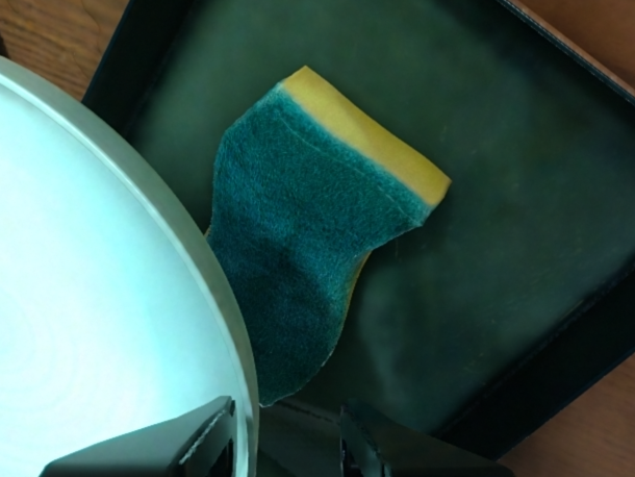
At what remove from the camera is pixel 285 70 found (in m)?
0.286

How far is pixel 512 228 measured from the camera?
0.930 ft

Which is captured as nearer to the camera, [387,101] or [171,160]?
[387,101]

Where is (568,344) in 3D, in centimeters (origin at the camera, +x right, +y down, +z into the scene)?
(8.4, 3.5, 28.3)

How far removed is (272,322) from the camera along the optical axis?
30.8 centimetres

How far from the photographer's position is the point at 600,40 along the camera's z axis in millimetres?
256

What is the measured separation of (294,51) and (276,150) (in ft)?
0.119

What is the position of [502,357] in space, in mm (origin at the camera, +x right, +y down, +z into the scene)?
(67, 44, 308)

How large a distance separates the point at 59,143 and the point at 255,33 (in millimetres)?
106

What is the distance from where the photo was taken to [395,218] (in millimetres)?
268

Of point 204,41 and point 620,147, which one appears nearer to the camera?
point 620,147

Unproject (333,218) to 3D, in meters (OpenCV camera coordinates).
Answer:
(0.005, -0.007, 0.279)

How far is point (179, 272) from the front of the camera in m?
0.205

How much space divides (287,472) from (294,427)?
27 mm

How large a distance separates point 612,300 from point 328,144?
10.5 cm

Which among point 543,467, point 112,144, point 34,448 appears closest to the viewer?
point 112,144

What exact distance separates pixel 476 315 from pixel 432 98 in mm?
82

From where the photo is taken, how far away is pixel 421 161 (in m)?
0.280

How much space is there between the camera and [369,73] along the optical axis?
0.907 ft

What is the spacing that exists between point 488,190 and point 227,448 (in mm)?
133

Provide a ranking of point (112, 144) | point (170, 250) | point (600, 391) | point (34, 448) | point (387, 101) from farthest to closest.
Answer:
1. point (600, 391)
2. point (387, 101)
3. point (34, 448)
4. point (170, 250)
5. point (112, 144)

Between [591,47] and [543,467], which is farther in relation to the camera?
[543,467]

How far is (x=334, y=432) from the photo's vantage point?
1.157 feet
